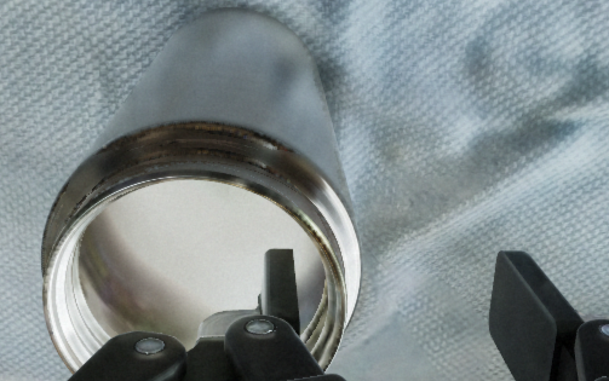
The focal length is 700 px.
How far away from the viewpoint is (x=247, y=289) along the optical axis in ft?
0.829

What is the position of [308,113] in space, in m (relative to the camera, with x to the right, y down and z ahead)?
(0.001, -0.024, 0.217)

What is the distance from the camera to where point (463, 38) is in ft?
1.171

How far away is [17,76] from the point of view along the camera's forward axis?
35.5cm

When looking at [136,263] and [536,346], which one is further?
[136,263]

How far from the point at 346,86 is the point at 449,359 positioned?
18.9 centimetres

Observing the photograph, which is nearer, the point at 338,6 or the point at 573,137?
the point at 338,6

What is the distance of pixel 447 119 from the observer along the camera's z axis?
1.194ft

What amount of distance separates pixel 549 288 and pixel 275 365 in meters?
0.064

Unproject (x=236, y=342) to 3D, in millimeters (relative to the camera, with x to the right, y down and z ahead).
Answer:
(-11, 25, 114)

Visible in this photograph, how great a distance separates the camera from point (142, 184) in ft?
0.511

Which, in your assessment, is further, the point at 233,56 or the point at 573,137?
the point at 573,137

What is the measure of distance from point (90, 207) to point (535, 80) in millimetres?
270

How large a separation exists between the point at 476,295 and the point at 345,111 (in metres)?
0.141

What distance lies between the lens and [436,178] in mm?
385

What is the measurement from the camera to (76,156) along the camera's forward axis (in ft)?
1.224

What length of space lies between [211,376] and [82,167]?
0.079 metres

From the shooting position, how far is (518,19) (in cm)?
35.4

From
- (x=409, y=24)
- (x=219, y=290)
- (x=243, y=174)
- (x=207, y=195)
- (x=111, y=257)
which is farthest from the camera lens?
(x=409, y=24)

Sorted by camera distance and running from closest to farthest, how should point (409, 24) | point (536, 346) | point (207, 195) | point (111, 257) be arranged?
point (536, 346) → point (111, 257) → point (207, 195) → point (409, 24)

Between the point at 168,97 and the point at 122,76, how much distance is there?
0.174 m

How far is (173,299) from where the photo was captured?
0.242 m

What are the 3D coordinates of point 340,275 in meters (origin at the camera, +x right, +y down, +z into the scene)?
(0.009, 0.020, 0.167)
